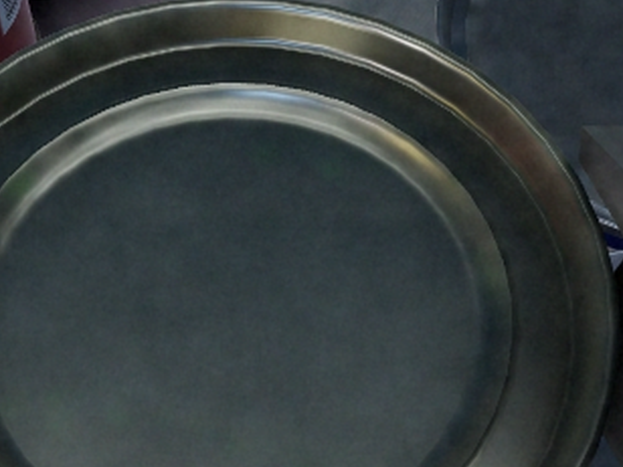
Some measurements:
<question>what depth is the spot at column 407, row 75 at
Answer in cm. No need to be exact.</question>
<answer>~12 cm</answer>
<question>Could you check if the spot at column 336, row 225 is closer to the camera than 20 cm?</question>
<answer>Yes</answer>
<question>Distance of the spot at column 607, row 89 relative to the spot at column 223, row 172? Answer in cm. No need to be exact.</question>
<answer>~16 cm</answer>
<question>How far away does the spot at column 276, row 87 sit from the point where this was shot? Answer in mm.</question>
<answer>~120 mm</answer>
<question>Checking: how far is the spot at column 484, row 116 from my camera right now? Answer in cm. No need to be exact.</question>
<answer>~12 cm</answer>
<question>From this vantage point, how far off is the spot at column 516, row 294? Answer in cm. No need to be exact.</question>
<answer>~11 cm</answer>
